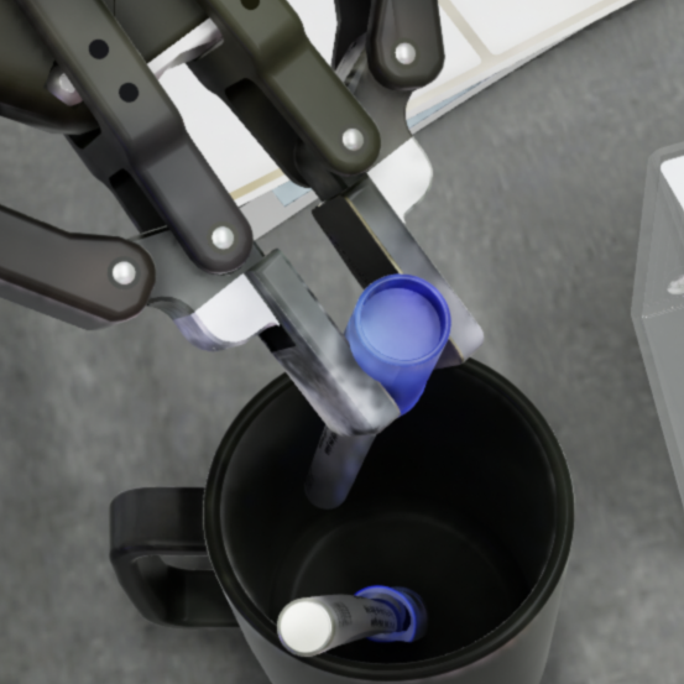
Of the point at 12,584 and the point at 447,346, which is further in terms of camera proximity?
the point at 12,584

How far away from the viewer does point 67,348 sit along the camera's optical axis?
0.539 metres

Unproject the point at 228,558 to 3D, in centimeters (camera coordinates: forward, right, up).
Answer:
(40.2, -2.5, -4.8)

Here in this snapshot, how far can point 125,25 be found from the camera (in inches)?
12.46

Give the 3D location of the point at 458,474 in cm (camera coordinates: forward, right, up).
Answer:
(47.7, 3.1, -3.5)

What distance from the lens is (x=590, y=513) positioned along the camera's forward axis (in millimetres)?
513

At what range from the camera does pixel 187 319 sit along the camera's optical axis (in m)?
0.325

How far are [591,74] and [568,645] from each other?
0.615 feet

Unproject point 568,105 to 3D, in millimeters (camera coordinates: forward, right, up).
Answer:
(570, 72, 75)

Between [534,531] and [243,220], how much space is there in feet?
0.538

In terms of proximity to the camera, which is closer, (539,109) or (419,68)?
(419,68)

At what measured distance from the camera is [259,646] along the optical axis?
1.352ft

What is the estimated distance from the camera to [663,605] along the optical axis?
0.500 m

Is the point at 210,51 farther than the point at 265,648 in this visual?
No

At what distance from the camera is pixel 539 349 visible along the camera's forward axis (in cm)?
53.4

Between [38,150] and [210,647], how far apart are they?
173 millimetres

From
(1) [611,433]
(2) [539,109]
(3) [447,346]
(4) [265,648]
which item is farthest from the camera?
(2) [539,109]

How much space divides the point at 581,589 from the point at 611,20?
19.3 cm

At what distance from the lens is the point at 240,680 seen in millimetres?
488

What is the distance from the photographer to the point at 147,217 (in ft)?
1.103

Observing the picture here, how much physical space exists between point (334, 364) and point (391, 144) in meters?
0.043

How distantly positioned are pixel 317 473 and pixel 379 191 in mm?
106

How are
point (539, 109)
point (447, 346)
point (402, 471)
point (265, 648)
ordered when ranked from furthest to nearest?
1. point (539, 109)
2. point (402, 471)
3. point (265, 648)
4. point (447, 346)
